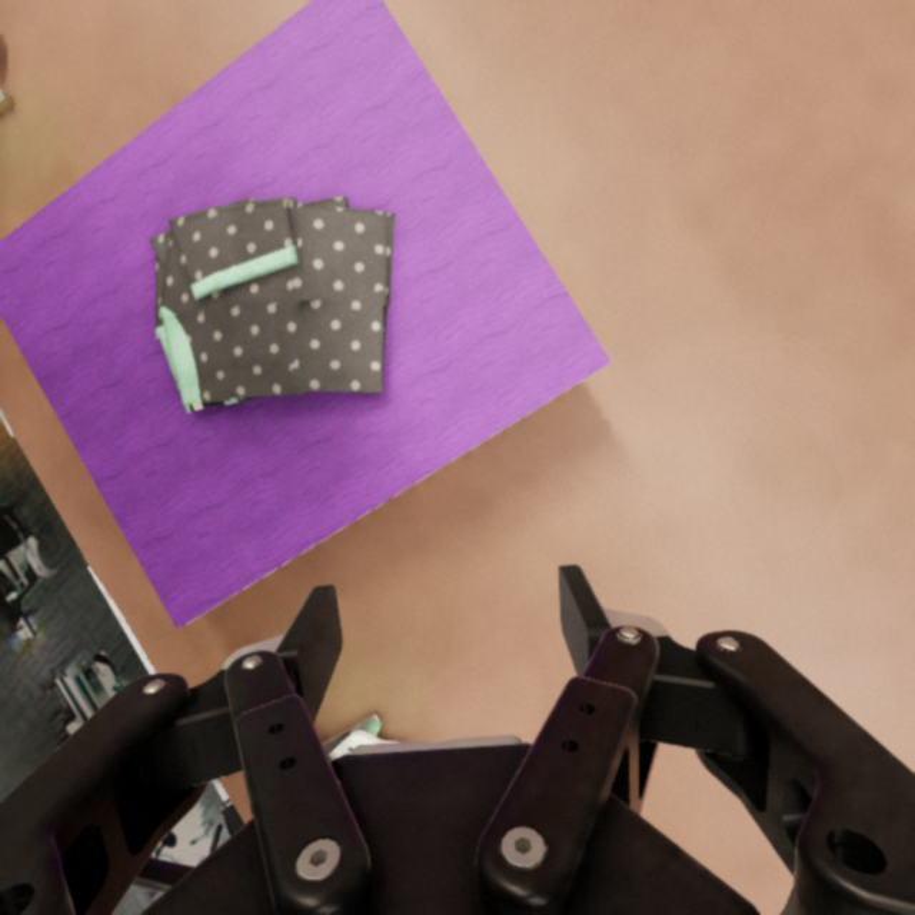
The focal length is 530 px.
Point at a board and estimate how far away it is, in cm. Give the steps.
Location: (439, 401)
Opposite edges: (63, 427), (487, 166)
Apparent span = √((487 − 63)² + (427 − 166)²) = 498 px
Real span ≈ 49.1 cm
Distance from the camera = focal length × real span ÷ apparent span = 530 × 49.1 ÷ 498 = 52.3 cm
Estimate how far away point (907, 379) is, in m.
0.529
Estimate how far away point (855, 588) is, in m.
0.539
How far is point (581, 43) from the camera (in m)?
0.565
